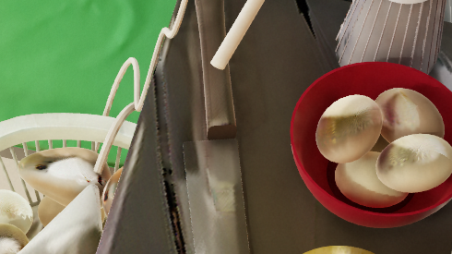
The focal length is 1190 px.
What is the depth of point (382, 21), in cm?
85.7
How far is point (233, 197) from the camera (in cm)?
86.4
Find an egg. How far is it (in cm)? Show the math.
Position in the image: (355, 138)
Endpoints: (323, 155), (375, 102)
Size in pixels = √((375 - 323)² + (155 - 102)²) = 74 px
Physical size ≈ 5.1 cm
Distance = focal length × physical size / size in pixels = 1190 × 5.1 / 74 = 82.0 cm
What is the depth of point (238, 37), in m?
0.750
